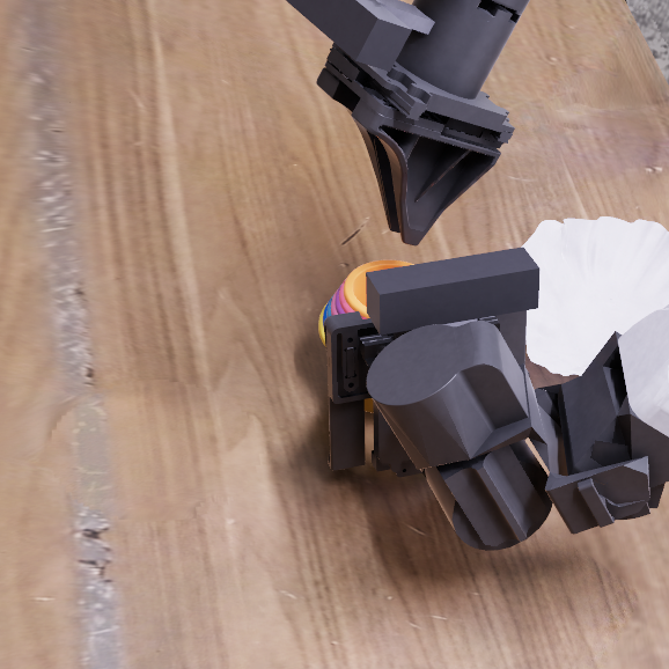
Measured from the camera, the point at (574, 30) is 1.586 metres away.
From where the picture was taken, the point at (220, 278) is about 1.306 metres away.
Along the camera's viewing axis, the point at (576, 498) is 0.998 metres out.
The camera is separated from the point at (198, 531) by 1.120 metres.
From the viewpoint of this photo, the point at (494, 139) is 1.116 metres away.
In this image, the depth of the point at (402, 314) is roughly 1.035 metres.
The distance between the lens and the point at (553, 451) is 1.018 metres.
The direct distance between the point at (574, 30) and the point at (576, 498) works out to 0.679 metres.
